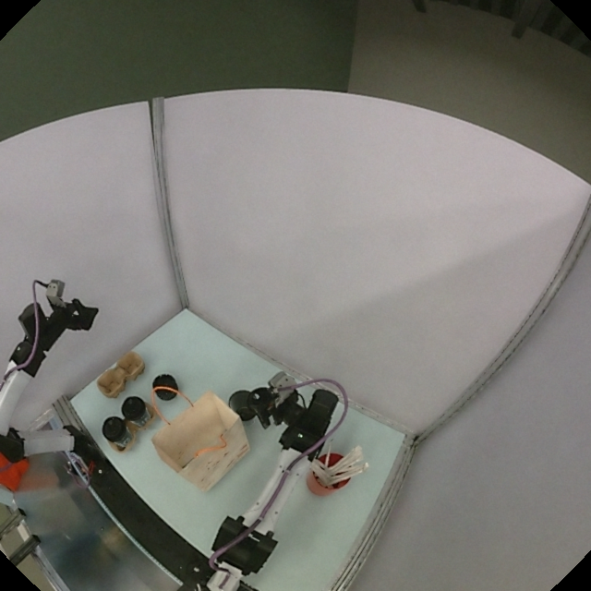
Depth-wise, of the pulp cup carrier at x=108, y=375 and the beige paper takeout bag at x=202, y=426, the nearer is the beige paper takeout bag.
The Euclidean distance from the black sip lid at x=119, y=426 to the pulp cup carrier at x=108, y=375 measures 27 cm.
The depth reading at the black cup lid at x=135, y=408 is 70 cm.
